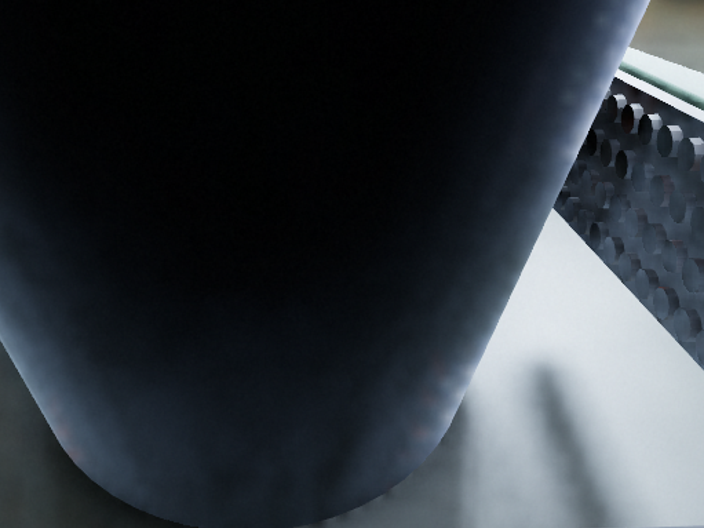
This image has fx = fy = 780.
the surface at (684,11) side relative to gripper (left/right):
right
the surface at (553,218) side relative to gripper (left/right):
right
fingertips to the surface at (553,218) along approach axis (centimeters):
1.1
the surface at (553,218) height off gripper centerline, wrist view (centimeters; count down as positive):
2.5
